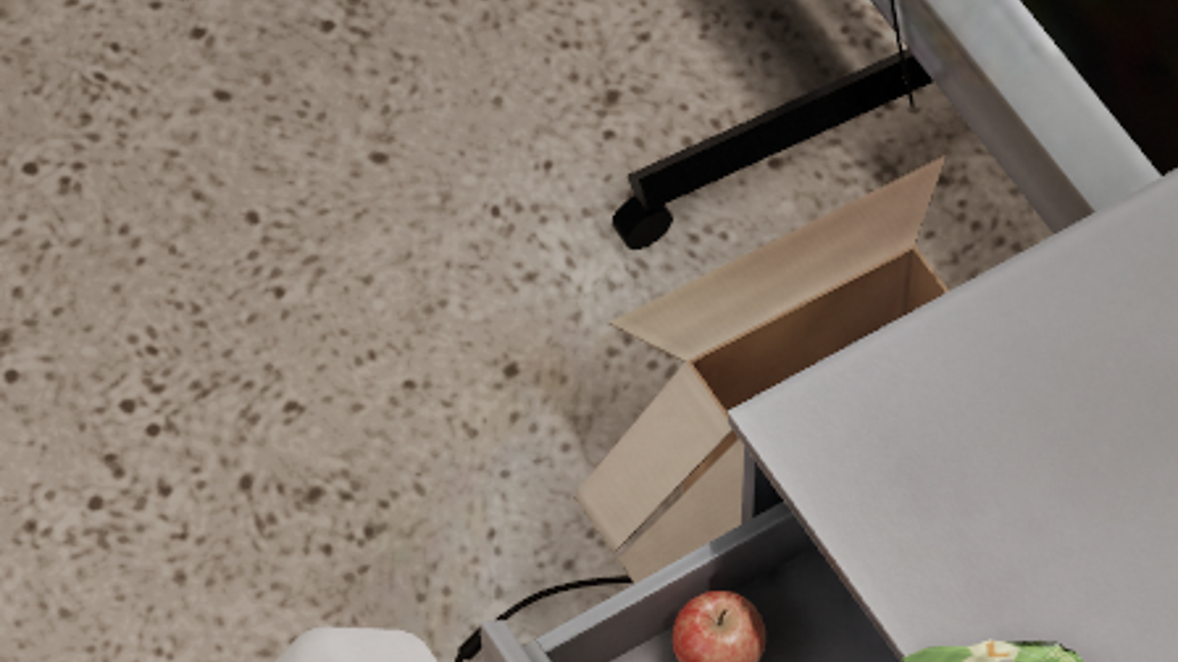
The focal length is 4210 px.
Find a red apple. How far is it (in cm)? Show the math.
Pixel: (719, 629)
Opposite edges: (673, 637), (765, 637)
Span in the image = 765 - 673 = 92 px
Actual span: about 7.9 cm
Depth = focal length * actual span / span in the image = 4210 * 7.9 / 92 = 361.5 cm
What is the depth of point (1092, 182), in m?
4.101
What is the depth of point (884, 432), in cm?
352.9
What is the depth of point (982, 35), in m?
4.182
